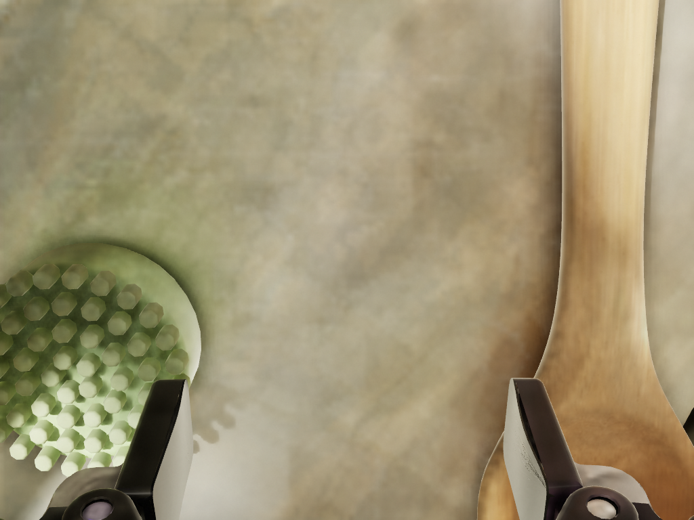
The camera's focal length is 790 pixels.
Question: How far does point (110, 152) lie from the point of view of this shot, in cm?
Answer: 22 cm.

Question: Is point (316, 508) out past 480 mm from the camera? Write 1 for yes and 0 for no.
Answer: 0

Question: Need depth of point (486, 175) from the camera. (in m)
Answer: 0.22 m.

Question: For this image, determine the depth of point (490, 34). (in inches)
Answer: 8 in.

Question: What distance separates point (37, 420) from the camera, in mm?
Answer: 219 mm.

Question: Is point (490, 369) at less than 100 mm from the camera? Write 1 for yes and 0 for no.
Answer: 0

